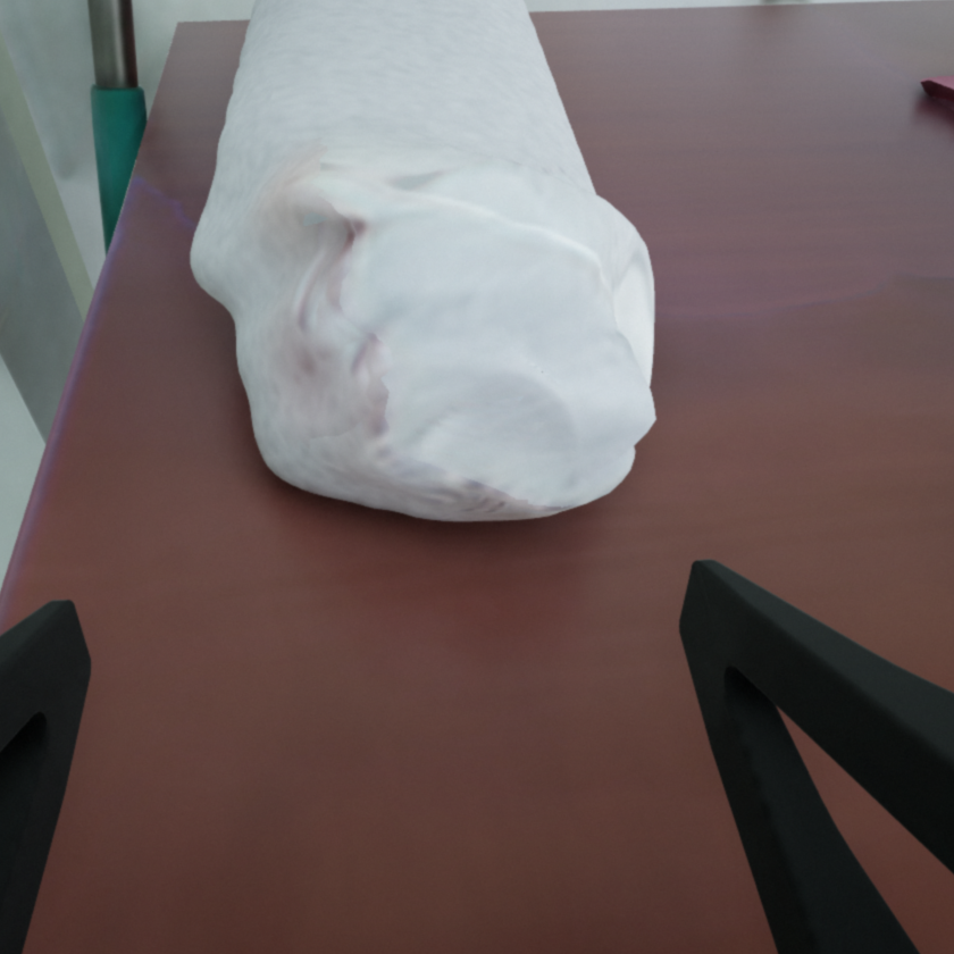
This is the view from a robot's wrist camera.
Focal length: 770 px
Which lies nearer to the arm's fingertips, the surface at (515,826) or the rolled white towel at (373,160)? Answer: surface at (515,826)
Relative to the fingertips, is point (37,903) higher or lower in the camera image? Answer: lower
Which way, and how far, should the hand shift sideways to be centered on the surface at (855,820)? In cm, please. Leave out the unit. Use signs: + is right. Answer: 10.0
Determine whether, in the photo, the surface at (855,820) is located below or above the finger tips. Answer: below
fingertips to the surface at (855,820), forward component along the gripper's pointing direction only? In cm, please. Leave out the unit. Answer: 1.2
